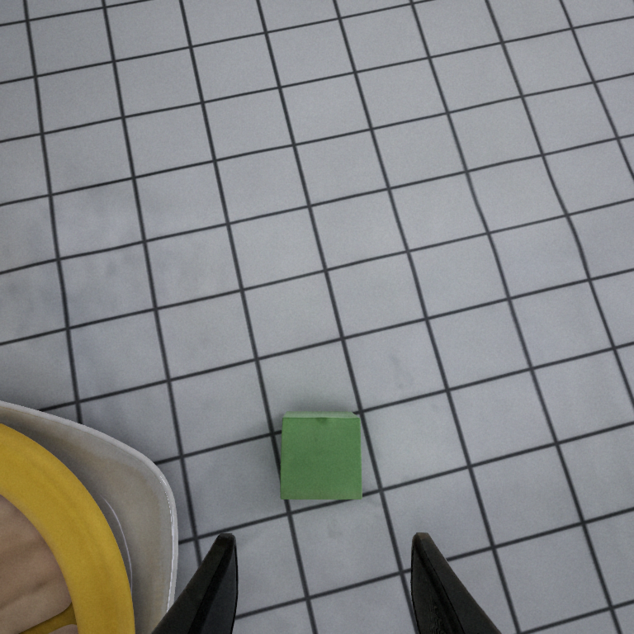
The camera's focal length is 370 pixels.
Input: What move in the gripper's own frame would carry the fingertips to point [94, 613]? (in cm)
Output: left by 9.1; down by 4.7; forward by 1.5
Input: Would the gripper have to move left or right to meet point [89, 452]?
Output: left
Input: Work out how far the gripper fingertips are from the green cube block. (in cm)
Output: 4.3
